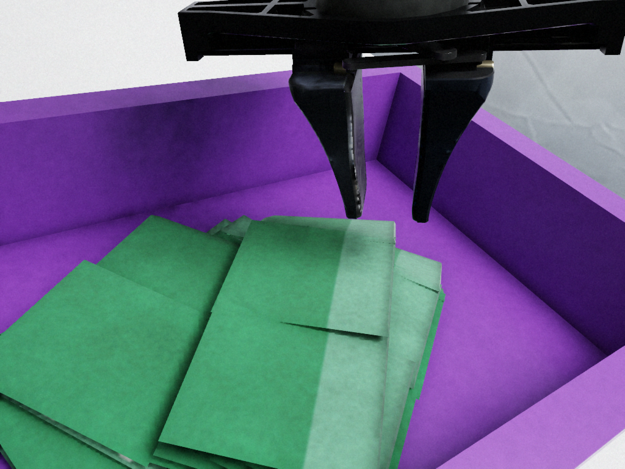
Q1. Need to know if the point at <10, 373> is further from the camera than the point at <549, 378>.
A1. No.

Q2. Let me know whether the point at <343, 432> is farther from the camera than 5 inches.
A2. Yes.

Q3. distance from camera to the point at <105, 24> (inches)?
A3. 22.8 inches.

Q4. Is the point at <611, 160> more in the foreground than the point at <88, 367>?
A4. No.

